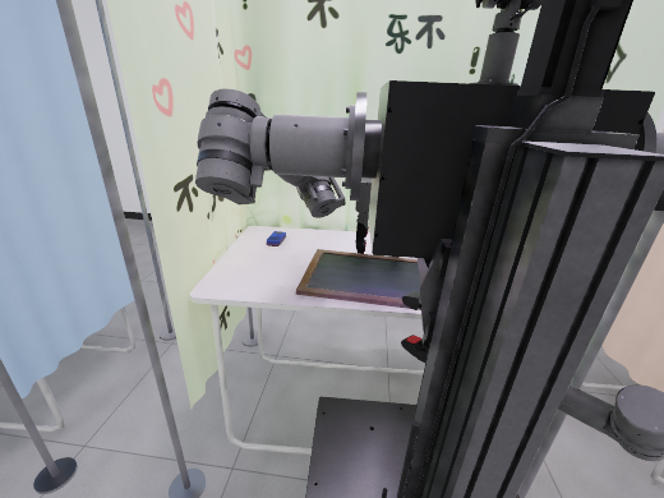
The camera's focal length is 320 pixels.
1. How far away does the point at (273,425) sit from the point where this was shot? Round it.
about 135 cm
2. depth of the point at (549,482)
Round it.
about 118 cm
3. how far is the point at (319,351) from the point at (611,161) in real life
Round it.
about 168 cm
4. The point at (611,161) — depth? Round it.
about 24 cm
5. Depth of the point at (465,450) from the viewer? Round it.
about 38 cm
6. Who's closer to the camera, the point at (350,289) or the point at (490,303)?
the point at (490,303)
